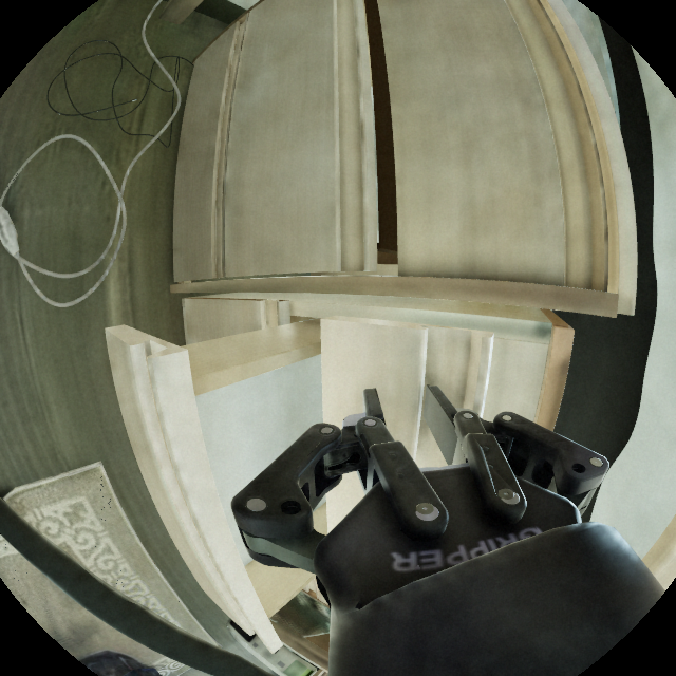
**Who is nearer to the camera, the drawer at <193, 184> or point <438, 509>? Format: JSON**
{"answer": "point <438, 509>"}

**In the actual world, the white power cable at <96, 155> is how far from point <397, 621> in m? Round it. Format: JSON**
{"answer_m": 0.71}

**Is the distance from the camera to point <468, 198> greater than the distance to point <120, 280>? Format: JSON**
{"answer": false}

**What's the depth to the white power cable at <96, 155> in m? Round it. Format: JSON**
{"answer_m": 0.34}

**What depth does the camera see point <256, 543> at in m? Round it. Format: JSON**
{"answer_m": 0.07}

**Please compute the straight-line distance between the drawer at <193, 184> and point <468, 198>. I need it in m. Round it. Format: JSON**
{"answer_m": 0.49}

**From the camera, how far is point <397, 621> in m? Round it. Format: JSON**
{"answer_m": 0.03}

